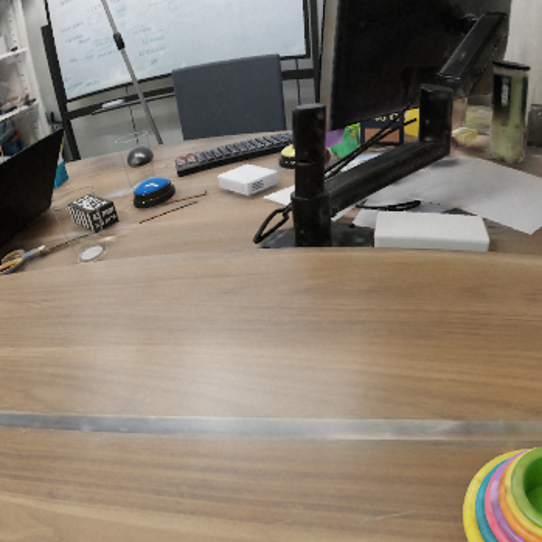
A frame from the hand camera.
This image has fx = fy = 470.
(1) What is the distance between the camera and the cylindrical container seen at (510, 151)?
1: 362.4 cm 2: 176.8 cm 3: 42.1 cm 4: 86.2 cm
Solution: 4
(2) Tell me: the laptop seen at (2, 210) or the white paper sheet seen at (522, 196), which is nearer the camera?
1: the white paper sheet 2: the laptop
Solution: 1
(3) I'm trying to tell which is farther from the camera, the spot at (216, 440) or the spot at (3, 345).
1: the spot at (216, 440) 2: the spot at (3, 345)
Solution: 2
